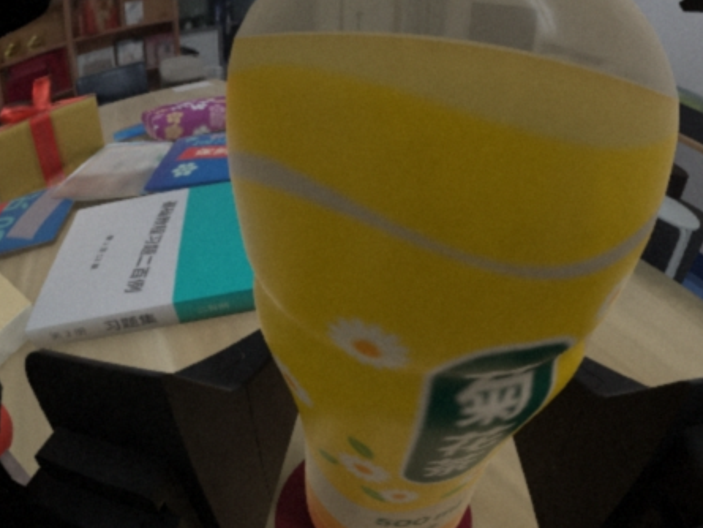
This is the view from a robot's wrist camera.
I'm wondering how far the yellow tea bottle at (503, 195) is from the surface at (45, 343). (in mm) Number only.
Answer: 318
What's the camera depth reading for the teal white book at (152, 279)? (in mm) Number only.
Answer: 258
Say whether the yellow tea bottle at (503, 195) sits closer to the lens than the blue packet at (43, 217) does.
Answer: yes
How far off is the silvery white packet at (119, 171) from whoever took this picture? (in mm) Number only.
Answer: 439
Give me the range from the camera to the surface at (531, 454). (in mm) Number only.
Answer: 75
